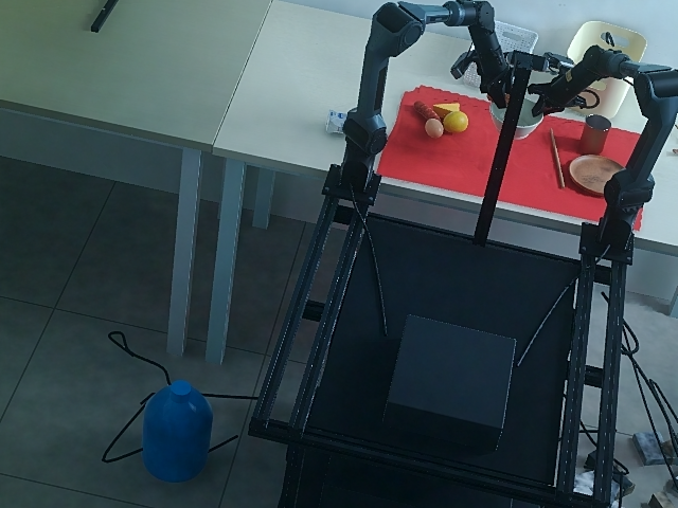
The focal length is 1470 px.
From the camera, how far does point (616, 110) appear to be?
12.414 feet

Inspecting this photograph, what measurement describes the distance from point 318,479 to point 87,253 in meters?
1.210

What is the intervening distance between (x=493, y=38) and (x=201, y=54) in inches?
31.99

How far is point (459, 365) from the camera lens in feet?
9.685

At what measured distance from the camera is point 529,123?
351.3 cm

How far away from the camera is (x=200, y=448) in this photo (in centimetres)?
361.6

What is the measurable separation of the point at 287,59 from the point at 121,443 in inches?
42.34

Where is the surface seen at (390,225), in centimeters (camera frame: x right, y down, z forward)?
(11.8, -6.4, 336.6)

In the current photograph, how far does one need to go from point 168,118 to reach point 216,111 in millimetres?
122

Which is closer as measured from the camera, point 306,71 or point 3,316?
point 306,71

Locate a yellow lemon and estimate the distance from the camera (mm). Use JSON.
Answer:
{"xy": [457, 124], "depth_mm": 3618}

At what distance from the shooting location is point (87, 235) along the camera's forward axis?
4.318 m

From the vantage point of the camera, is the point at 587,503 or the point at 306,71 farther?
the point at 306,71

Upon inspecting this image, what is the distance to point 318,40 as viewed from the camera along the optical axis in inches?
153.28

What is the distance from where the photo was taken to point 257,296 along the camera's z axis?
4.218 m

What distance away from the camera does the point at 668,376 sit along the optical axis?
13.777 ft

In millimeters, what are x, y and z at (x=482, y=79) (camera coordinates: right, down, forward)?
(331, -402, 3390)

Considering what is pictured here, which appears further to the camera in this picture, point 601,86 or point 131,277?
point 131,277
